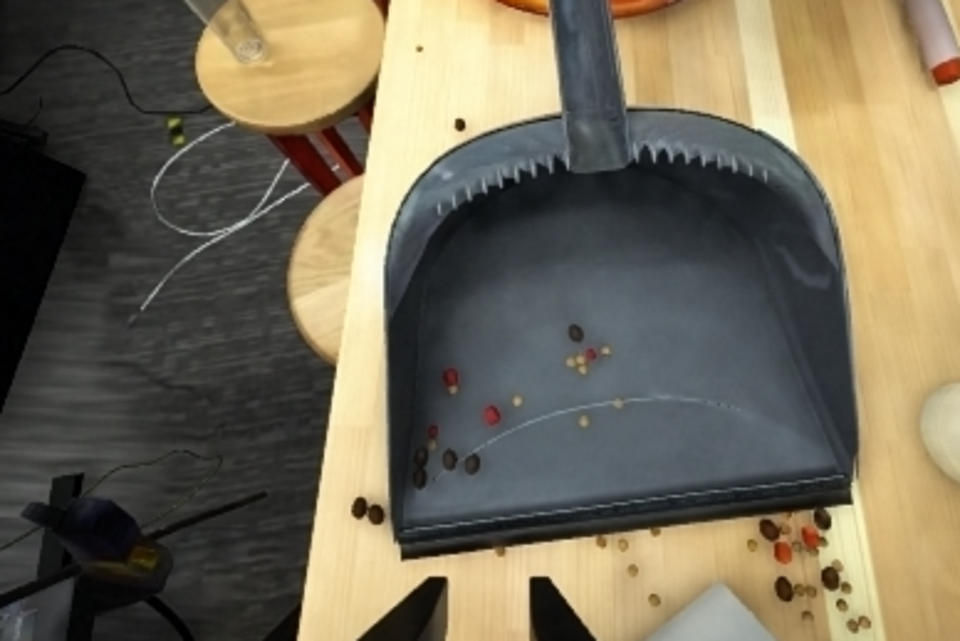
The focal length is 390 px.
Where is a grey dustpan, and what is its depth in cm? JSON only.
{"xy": [748, 295], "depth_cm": 22.8}
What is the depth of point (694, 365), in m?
0.212
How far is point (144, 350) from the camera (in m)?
1.177
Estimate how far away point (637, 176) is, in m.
0.250
